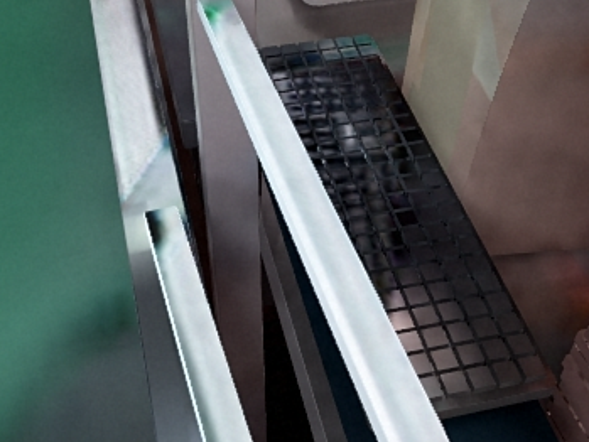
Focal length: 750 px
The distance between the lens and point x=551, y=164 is 61.3 cm.
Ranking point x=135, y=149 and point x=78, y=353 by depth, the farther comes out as point x=135, y=149.
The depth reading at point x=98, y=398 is 53.6 cm.
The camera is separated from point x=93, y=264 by 62.2 cm.
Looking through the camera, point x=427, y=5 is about 65.6 cm away.
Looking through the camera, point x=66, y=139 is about 72.8 cm away.
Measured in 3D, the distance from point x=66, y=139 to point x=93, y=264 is 16.4 cm.
